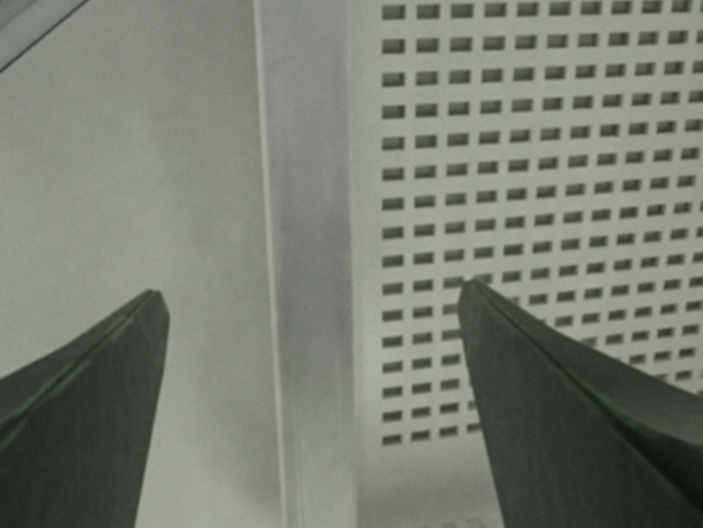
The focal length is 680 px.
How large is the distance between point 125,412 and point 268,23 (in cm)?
7.6

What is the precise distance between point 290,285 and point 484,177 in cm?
14.0

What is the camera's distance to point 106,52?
0.720 feet

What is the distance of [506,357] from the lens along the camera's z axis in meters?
0.115

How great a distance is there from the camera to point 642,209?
284mm

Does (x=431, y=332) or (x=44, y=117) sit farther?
(x=431, y=332)

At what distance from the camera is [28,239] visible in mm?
231

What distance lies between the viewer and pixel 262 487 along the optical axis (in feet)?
0.931

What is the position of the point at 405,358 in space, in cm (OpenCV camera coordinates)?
(2.2, 3.8, 27.7)

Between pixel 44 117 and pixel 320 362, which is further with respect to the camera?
pixel 44 117

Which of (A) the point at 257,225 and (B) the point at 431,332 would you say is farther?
(B) the point at 431,332

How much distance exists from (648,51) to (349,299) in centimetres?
18.5

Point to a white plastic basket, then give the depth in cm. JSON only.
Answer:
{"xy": [330, 146], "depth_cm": 13.5}

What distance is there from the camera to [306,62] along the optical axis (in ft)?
0.425

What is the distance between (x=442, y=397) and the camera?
0.942 feet

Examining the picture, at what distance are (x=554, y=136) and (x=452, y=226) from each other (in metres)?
0.053

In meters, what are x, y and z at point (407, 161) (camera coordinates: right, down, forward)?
(0.021, -0.038, 0.252)

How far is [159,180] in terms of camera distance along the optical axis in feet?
0.775
